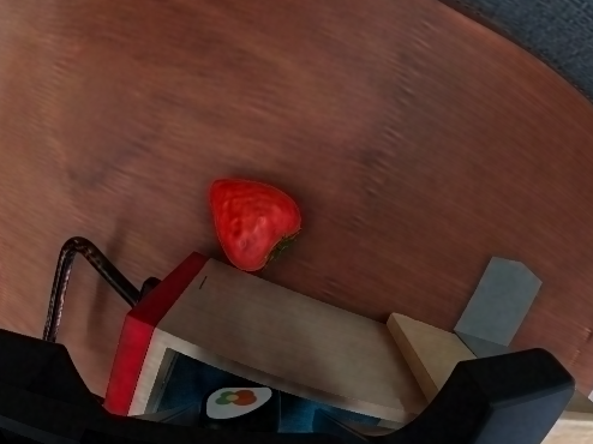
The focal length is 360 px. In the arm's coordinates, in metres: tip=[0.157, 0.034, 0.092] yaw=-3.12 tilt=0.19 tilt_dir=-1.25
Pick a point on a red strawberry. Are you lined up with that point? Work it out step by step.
Red strawberry: at (249, 226)
Going straight down, the gripper lands at: (259, 393)
Error right in the picture ≈ -0.008 m
Error up in the picture ≈ 0.079 m
Picture right, in the arm's axes = (cos(yaw), sin(yaw)) = (cos(-3.12), sin(-3.12)) = (-1.000, -0.022)
Picture up, in the arm's axes = (-sin(yaw), cos(yaw)) = (0.022, -1.000)
Move = error right × picture right + error up × picture up = -0.008 × (-1.000, -0.022) + 0.079 × (0.022, -1.000) = (0.010, -0.079) m
New position = tip + move = (0.157, 0.034) + (0.010, -0.079) = (0.167, -0.045) m
Length of the move = √(0.010² + (-0.079)²) = 0.080 m
Lined up (within 0.02 m)? 0.080 ≥ 0.02, so no
